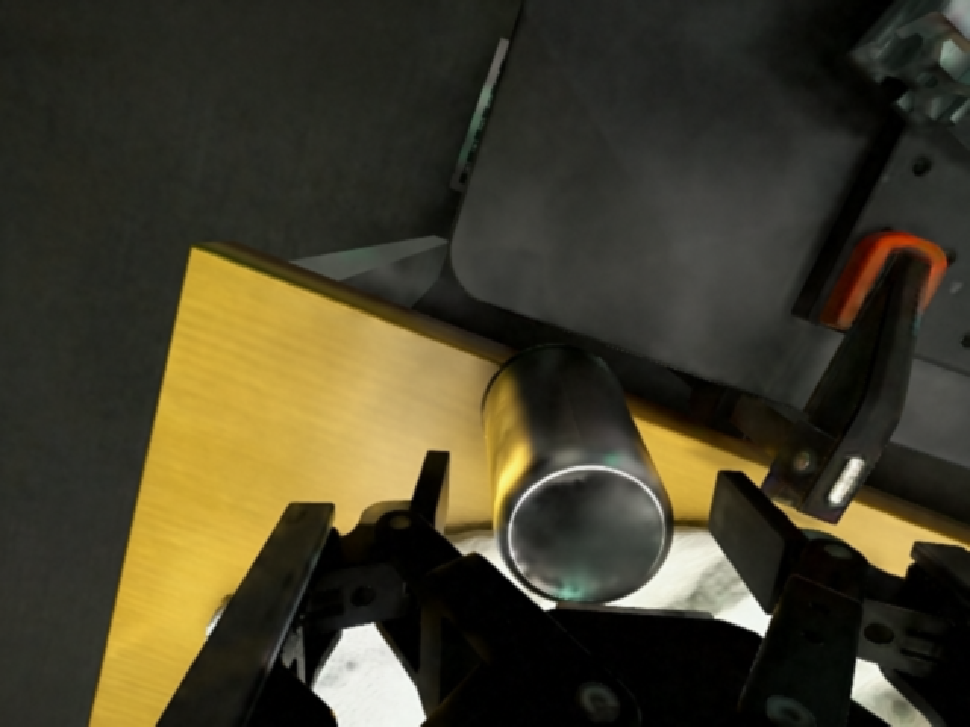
<question>Wider than 2.8 centimeters? I mean the steel cup at (567, 408). Write 1 for yes and 0 for no.</question>
<answer>1</answer>
<question>From the camera, how far is the steel cup at (567, 408)? Answer in a sentence.</question>
<answer>I'd estimate 15.8 centimeters.</answer>
